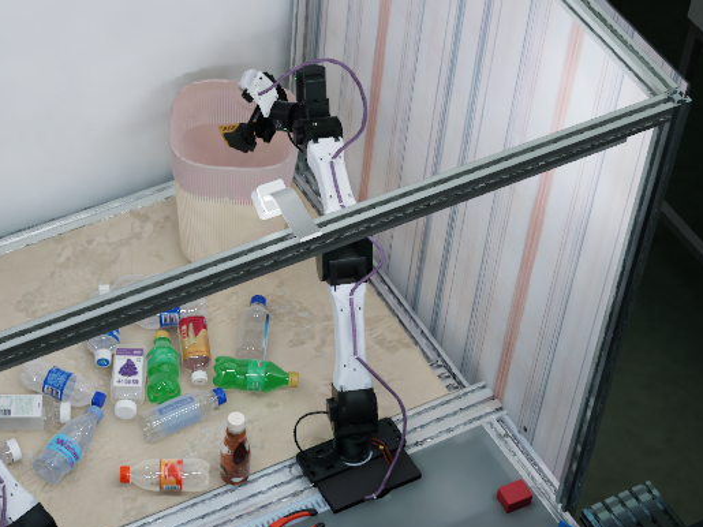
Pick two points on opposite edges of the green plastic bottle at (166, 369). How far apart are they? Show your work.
Real size ≈ 6.2 cm
Edges: (146, 369), (179, 369)
Size in the image = 179 - 146 = 33 px
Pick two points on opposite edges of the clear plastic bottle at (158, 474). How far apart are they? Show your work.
Real size ≈ 14.7 cm
Edges: (127, 474), (208, 474)
Size in the image = 208 - 127 = 81 px
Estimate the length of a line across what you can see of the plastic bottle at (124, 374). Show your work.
Real size ≈ 6.3 cm
Edges: (112, 374), (145, 376)
Size in the image = √((145 - 112)² + (376 - 374)²) = 33 px
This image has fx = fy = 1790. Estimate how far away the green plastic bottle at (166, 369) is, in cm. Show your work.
Distance = focal length · real size / size in the image = 1790 · 6.2 / 33 = 336.3 cm
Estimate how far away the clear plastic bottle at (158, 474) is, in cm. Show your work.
Distance = focal length · real size / size in the image = 1790 · 14.7 / 81 = 324.9 cm
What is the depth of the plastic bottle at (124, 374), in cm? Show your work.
Distance = focal length · real size / size in the image = 1790 · 6.3 / 33 = 341.7 cm
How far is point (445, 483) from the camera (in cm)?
326.5
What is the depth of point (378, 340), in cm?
348.3
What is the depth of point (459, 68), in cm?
310.9
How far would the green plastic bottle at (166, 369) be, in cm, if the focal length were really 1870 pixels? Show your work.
Distance = focal length · real size / size in the image = 1870 · 6.2 / 33 = 351.3 cm
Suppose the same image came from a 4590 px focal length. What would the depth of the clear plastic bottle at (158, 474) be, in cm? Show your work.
Distance = focal length · real size / size in the image = 4590 · 14.7 / 81 = 833.0 cm
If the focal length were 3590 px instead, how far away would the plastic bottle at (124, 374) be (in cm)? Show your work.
Distance = focal length · real size / size in the image = 3590 · 6.3 / 33 = 685.4 cm
